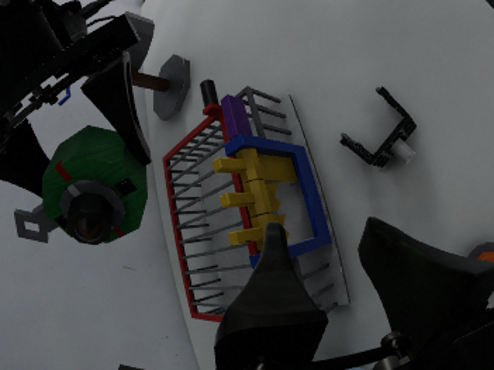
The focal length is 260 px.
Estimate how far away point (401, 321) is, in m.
0.074
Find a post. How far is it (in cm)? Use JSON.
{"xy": [169, 92], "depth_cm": 47.9}
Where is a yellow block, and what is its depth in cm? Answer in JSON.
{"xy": [262, 201], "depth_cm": 19.1}
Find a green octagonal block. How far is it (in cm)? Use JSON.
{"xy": [110, 155], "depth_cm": 13.4}
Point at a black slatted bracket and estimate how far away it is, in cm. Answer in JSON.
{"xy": [399, 137], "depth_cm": 17.2}
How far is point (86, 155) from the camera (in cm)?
12.4
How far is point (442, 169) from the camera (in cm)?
16.4
